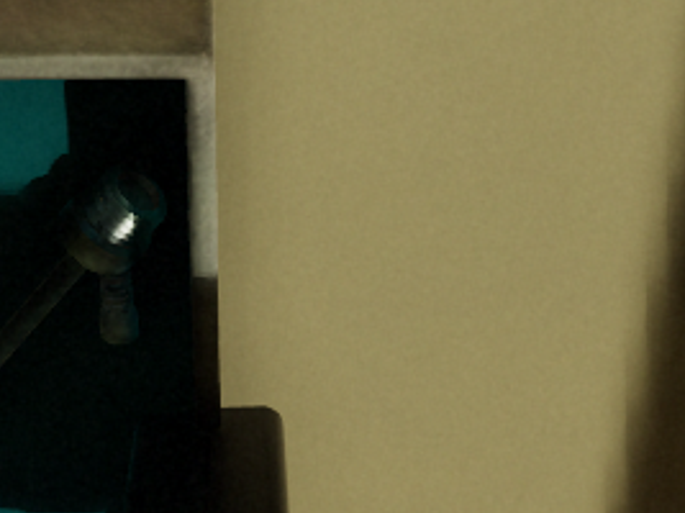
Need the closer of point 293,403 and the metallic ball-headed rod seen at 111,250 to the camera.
metallic ball-headed rod seen at 111,250
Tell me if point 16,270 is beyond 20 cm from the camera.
No.
